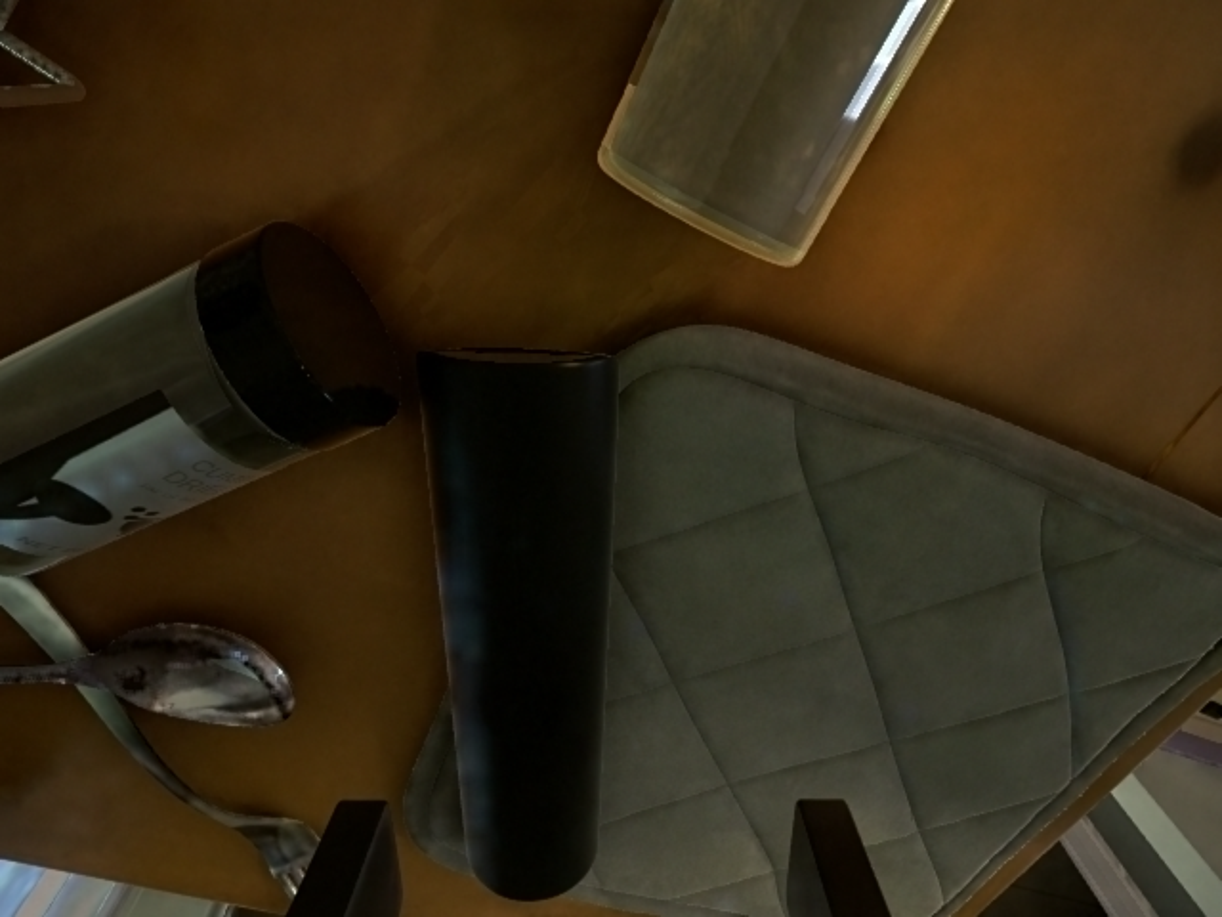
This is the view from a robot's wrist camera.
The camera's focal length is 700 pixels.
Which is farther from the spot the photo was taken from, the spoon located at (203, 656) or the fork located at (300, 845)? fork
